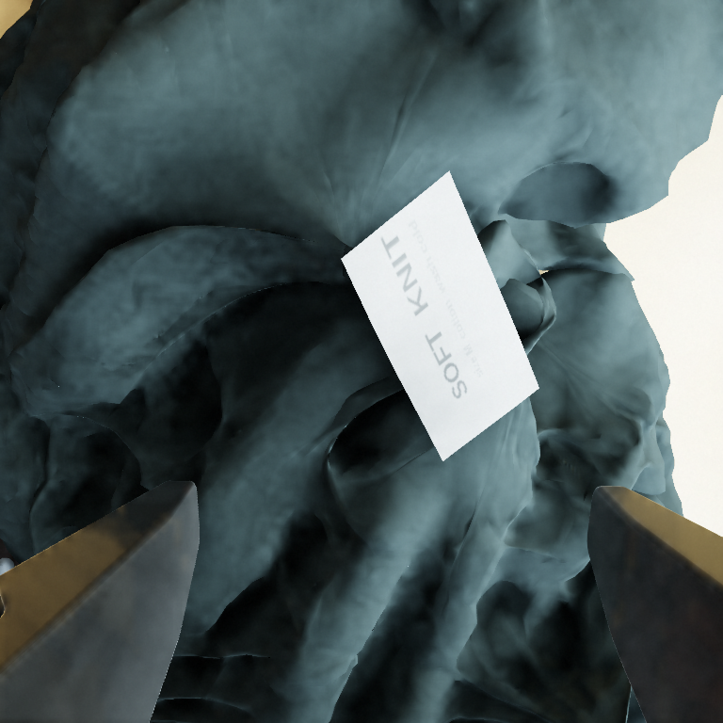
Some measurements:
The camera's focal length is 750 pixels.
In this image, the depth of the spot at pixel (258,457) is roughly 12.9 cm.
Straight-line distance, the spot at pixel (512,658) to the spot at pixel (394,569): 4.1 cm.
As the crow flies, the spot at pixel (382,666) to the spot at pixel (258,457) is 4.8 cm.
